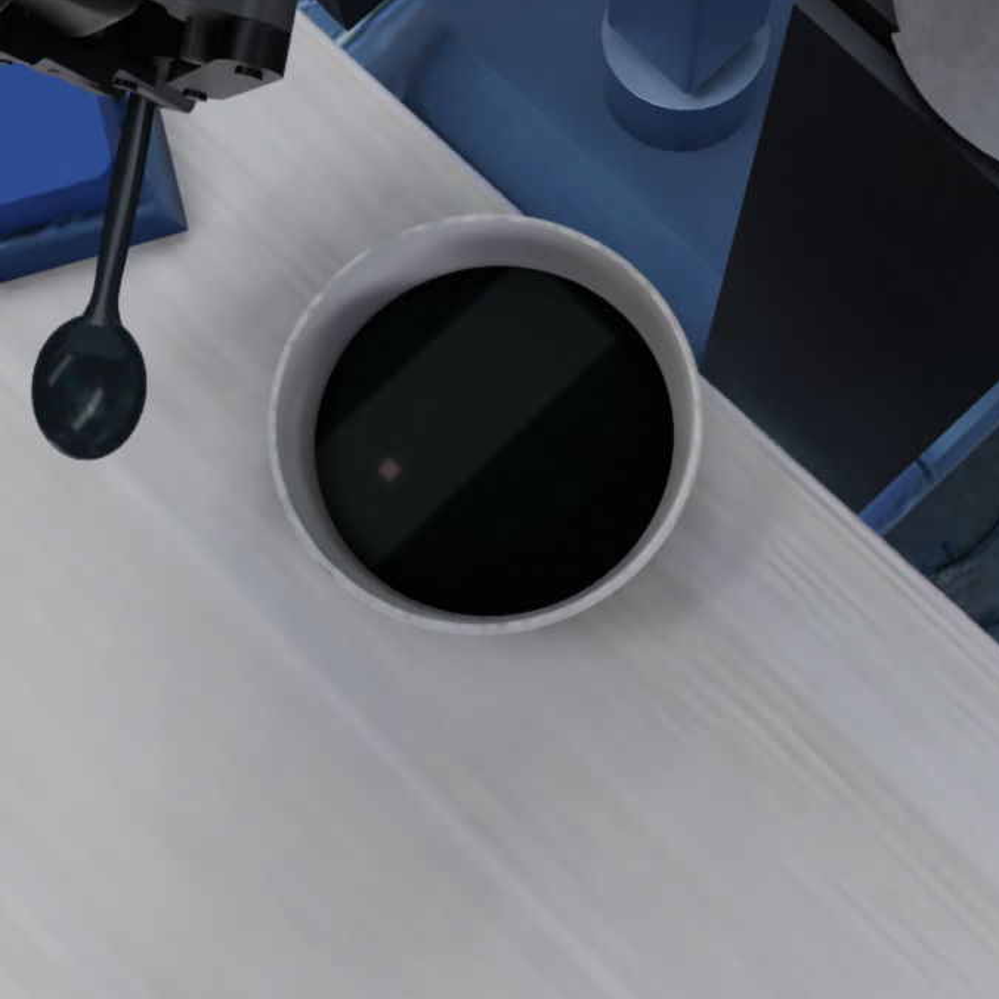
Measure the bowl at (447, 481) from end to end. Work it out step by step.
Actual size ≈ 12.0 cm
Endpoints: (267, 423), (703, 423)
Size in the image = 703 - 267 = 436 px
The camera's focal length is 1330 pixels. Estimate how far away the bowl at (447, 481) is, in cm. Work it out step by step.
Depth = focal length × actual size / size in the image = 1330 × 12.0 / 436 = 36.6 cm
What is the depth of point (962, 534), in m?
1.115
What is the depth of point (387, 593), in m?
0.371
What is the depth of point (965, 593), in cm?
110.4
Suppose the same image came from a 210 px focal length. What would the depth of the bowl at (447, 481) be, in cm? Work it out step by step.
Depth = focal length × actual size / size in the image = 210 × 12.0 / 436 = 5.8 cm
